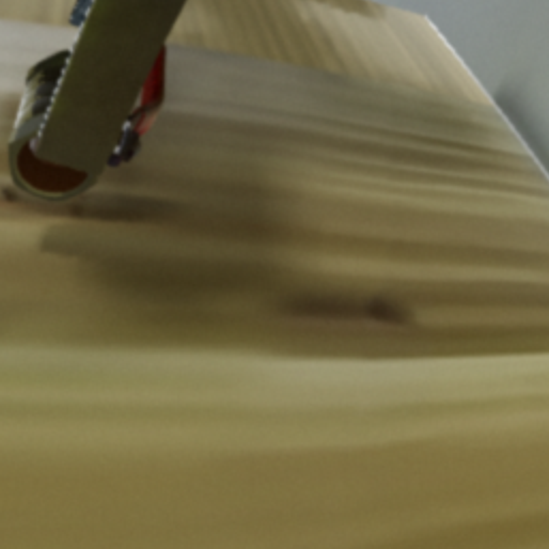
(1) which is nearer, the spot at (105,37) or the spot at (82,174)
Solution: The spot at (105,37) is closer.
(2) What's the depth of the spot at (110,95) in this frame in centimeters?
Solution: That's 16.9 cm.
(3) camera to the spot at (120,142) longer than camera to the spot at (167,11)?
Solution: yes
